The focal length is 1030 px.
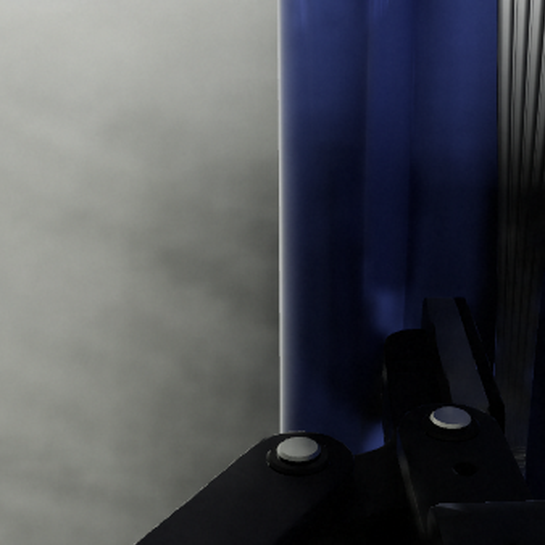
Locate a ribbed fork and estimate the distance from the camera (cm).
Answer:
[529, 81], 15.7 cm

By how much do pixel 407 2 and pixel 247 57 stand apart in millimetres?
32

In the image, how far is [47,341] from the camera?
19.6 centimetres

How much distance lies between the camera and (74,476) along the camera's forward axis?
0.680 ft

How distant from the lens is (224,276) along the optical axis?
0.185 metres

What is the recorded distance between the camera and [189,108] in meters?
0.174

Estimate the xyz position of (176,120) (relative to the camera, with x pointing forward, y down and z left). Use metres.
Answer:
(0.175, -0.026, 0.016)

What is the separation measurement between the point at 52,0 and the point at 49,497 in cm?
9.8

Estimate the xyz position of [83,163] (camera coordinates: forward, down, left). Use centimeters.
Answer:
(18.1, -1.9, 3.3)

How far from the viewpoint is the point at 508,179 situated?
16.3 centimetres

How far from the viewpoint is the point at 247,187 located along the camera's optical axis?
17.8 cm

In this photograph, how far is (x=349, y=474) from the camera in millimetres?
114

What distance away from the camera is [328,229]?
0.127 metres
